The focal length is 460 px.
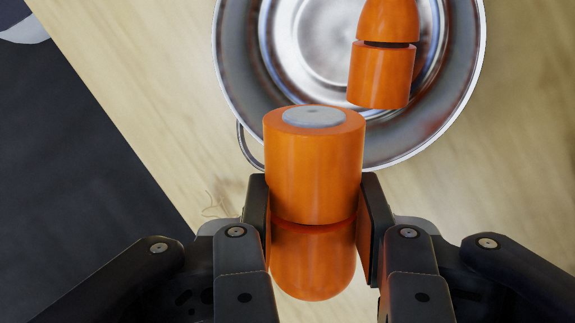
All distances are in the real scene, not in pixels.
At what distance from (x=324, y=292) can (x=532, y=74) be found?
177 mm

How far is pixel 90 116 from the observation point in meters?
1.240

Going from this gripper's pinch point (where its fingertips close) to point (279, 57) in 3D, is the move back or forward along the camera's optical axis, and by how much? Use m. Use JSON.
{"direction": "forward", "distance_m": 0.098}

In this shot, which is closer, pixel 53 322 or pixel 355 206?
pixel 53 322

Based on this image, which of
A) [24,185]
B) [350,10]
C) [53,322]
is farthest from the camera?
[24,185]

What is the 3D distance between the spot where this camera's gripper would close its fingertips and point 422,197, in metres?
0.143

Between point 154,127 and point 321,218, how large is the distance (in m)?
0.187

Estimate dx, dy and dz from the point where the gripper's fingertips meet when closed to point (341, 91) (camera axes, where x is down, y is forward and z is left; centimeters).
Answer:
(-5.4, 10.0, -2.2)

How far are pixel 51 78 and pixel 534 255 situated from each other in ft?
4.351

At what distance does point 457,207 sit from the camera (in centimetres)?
28.3

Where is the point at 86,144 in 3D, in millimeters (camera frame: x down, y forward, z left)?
(-48, 1275, 562)

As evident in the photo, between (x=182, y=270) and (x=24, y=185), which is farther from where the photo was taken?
(x=24, y=185)

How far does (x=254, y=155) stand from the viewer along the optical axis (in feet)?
0.959

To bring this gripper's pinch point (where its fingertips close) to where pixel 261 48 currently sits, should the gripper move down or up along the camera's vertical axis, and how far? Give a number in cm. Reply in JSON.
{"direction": "up", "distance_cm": 7.8}

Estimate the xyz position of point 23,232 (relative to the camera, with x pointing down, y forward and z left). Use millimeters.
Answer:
(225, 1432, 829)

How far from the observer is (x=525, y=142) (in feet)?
0.857

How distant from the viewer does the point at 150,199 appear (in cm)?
131.0

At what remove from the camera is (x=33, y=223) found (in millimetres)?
1411

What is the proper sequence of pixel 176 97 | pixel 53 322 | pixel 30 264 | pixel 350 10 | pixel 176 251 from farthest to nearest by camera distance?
1. pixel 30 264
2. pixel 176 97
3. pixel 350 10
4. pixel 176 251
5. pixel 53 322

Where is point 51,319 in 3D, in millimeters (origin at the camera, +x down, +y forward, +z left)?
(31, 89, 46)

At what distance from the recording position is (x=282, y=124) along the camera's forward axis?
0.457 feet

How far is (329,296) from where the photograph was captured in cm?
15.7

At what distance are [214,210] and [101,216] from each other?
1.168 meters

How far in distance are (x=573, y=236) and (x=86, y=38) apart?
0.321 meters

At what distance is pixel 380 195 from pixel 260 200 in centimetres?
3.7

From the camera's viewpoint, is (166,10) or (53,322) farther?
(166,10)

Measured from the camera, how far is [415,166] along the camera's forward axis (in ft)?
0.911
